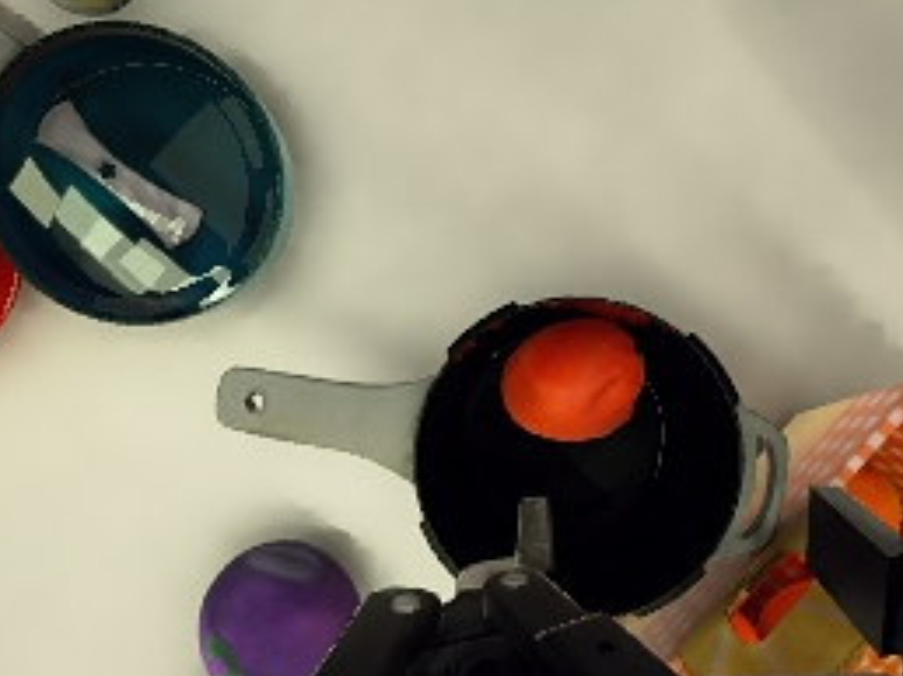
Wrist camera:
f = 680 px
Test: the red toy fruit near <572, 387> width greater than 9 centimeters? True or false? False.
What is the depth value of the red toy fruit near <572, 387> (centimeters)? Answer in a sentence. From where the picture was taken, the red toy fruit near <572, 387> is about 25.4 centimeters away.
